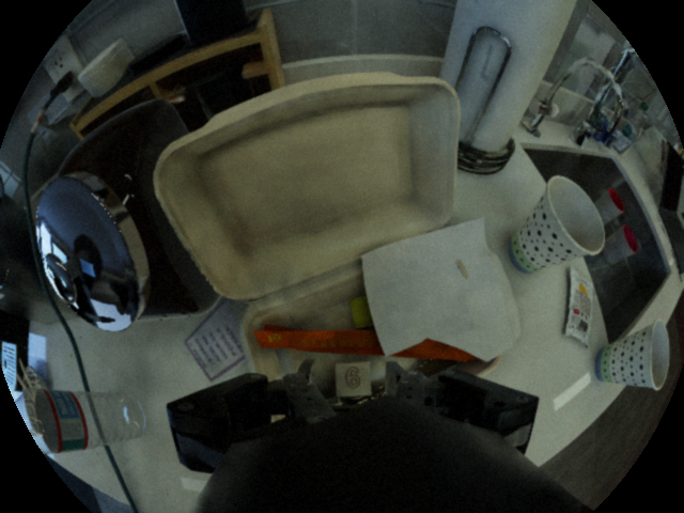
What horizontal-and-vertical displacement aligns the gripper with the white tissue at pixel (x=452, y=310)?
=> right by 3.8 inches, up by 1.5 inches
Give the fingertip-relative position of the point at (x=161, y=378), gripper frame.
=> left by 8.7 inches, down by 2.2 inches, forward by 2.5 inches
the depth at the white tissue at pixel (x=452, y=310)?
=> roughly 8.3 inches
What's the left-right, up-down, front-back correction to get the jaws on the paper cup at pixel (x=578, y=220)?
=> right by 10.5 inches, up by 5.0 inches, forward by 0.5 inches
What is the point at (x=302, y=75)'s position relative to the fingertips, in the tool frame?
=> left by 2.5 inches, up by 14.3 inches, forward by 3.2 inches
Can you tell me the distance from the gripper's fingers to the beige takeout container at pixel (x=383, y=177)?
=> roughly 7.0 inches
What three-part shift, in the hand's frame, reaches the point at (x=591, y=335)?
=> right by 14.1 inches, down by 1.0 inches, forward by 2.3 inches
